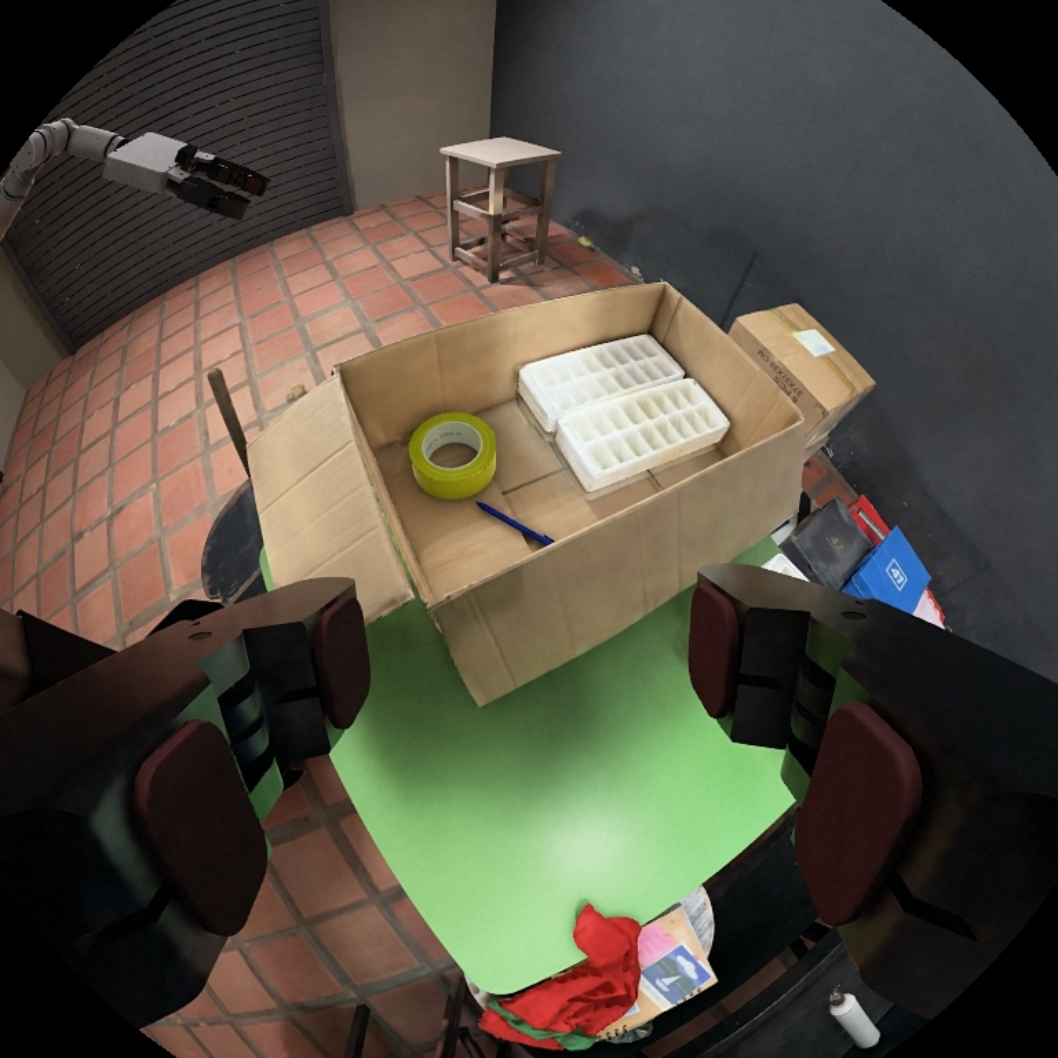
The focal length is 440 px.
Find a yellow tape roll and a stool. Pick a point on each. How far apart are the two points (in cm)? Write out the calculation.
Yellow tape roll: pixel (475, 475), depth ≈ 52.5 cm
Stool: pixel (455, 1000), depth ≈ 60.5 cm
Difference in the image plane ≈ 121.7 cm
Depth difference = 60.5 - 52.5 = 8.0 cm
Straight-line distance = √(difference in the image plane² + depth difference²) = √(121.7² + 8.0²) = 122.0 cm
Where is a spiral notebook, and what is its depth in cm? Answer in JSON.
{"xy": [668, 973], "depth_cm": 32.2}
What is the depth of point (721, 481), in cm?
42.2
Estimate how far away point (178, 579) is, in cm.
114.6
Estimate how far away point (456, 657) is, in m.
0.36
